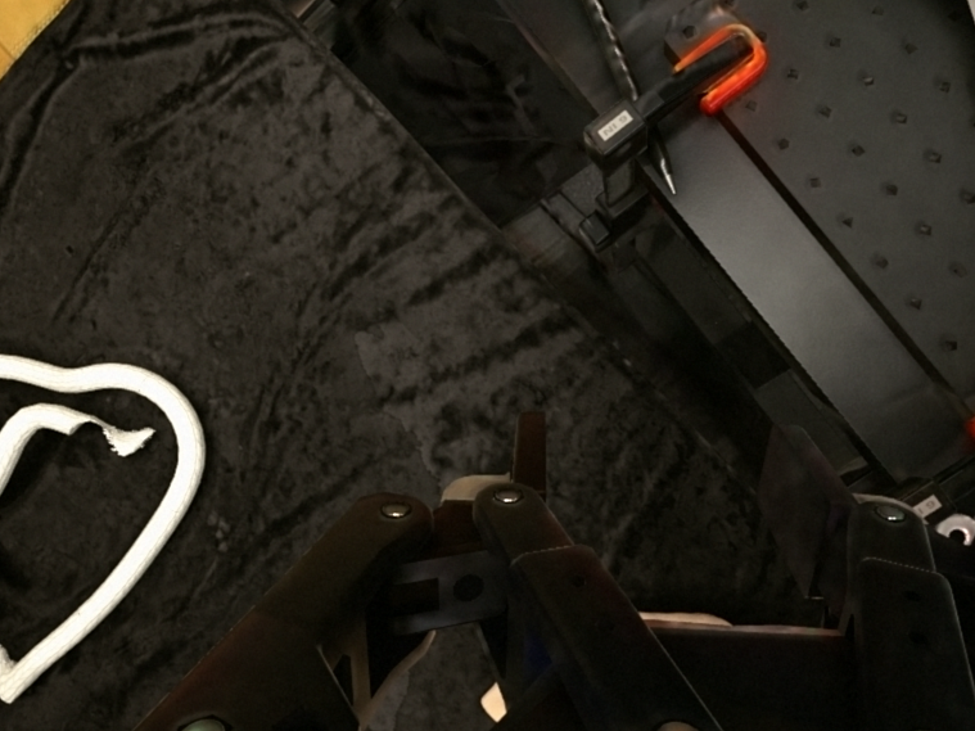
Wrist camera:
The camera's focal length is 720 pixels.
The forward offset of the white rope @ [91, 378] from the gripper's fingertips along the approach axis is 23.0 centimeters.
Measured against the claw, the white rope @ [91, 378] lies left.
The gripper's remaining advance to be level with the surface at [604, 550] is 17.6 centimeters.
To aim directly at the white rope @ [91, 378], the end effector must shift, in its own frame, down.
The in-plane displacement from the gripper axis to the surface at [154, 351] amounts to 26.4 centimeters left and 6.4 centimeters down.
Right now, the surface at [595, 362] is 22.9 centimeters from the gripper tips.
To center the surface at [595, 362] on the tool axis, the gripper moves 0.1 centimeters right and 5.7 centimeters down.
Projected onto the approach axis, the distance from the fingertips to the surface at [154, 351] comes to 25.7 centimeters.
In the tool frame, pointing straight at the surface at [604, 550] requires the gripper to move down.
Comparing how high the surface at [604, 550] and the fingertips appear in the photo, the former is lower.
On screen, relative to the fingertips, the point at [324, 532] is lower.
